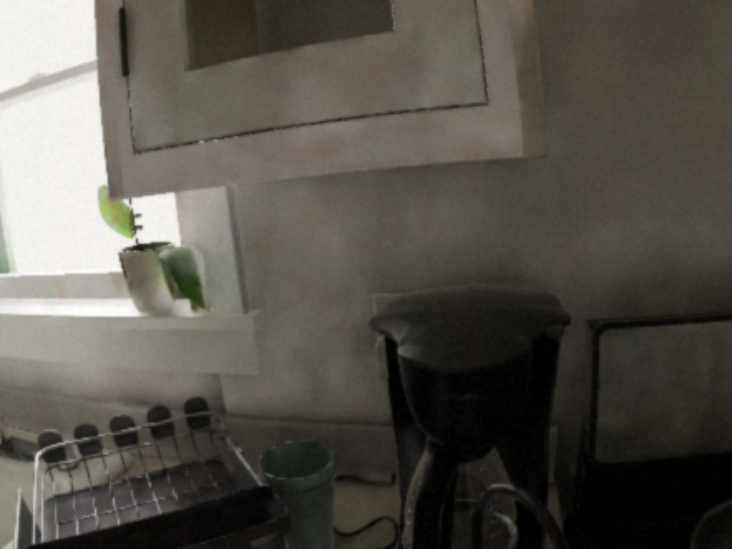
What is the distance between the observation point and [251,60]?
14.91 inches

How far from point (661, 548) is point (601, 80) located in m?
0.58

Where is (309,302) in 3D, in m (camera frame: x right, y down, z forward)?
(-0.082, 0.041, 0.778)

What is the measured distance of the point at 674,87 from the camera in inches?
23.41

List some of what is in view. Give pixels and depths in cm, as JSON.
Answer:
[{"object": "potted plant", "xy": [151, 271], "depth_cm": 80.0}, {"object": "grate", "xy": [646, 528], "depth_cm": 53.4}]

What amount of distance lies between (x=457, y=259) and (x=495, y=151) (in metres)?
0.37

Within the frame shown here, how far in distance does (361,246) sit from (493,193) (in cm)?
19.6

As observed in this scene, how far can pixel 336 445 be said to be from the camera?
80.4cm

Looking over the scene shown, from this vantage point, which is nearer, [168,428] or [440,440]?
[440,440]

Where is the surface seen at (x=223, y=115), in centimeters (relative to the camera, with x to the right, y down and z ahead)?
(-11.1, -12.4, 39.4)

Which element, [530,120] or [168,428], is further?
[168,428]

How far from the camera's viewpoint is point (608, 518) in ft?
1.97

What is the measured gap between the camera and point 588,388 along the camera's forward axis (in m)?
0.60

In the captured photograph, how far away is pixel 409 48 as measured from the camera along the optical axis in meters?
0.35

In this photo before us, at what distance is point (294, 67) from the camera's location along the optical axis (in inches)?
14.66

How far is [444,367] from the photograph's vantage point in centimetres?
45.0

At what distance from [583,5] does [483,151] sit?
0.41 meters

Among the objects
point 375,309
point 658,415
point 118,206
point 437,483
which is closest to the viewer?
point 437,483
